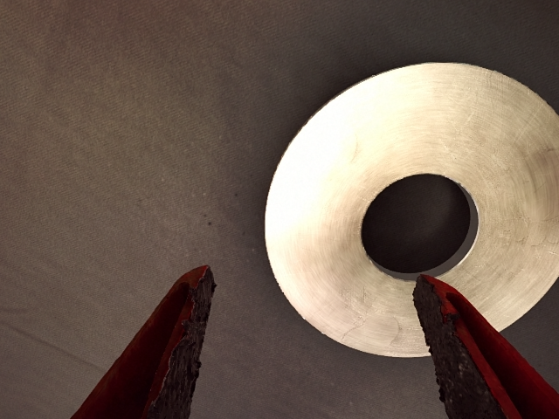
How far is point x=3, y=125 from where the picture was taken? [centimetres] The camera is 17.7 cm from point x=3, y=125.
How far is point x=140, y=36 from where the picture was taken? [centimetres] The camera is 16.2 cm from point x=140, y=36.
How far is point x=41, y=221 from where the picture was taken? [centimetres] The camera is 19.3 cm from point x=41, y=221.
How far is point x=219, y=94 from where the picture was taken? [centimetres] The camera is 16.9 cm from point x=219, y=94.
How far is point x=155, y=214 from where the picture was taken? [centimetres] The camera is 19.0 cm from point x=155, y=214.
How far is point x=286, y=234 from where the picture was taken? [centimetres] The camera is 15.3 cm from point x=286, y=234.
